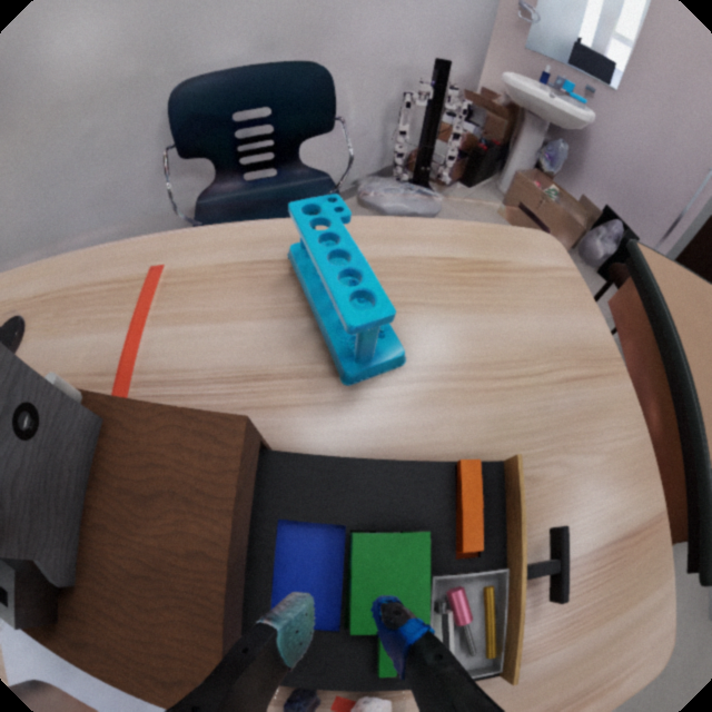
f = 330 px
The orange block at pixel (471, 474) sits 8 inches from the camera.
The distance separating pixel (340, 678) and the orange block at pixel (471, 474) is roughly 7 inches.
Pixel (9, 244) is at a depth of 21 inches.
